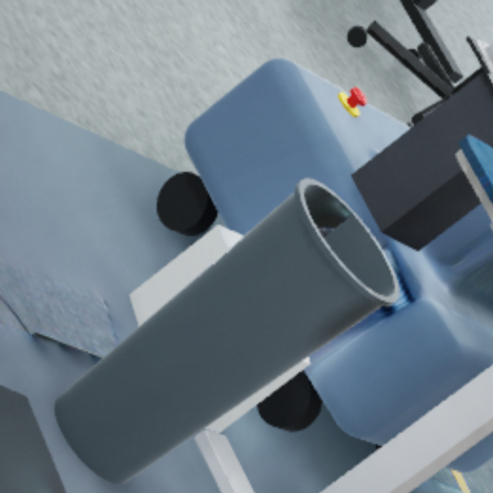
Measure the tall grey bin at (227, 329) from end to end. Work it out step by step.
Actual span ≈ 59.5 cm
Opposite edges: (61, 432), (367, 228)
Span in the image = √((367 - 61)² + (432 - 228)²) = 368 px
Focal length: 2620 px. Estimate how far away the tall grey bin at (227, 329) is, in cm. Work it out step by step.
Depth = focal length × actual span / span in the image = 2620 × 59.5 / 368 = 423.6 cm
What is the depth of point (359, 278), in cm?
426.9
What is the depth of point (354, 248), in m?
4.278
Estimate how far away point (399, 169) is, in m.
4.882
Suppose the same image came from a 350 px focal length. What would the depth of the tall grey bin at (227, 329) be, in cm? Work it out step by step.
Depth = focal length × actual span / span in the image = 350 × 59.5 / 368 = 56.6 cm
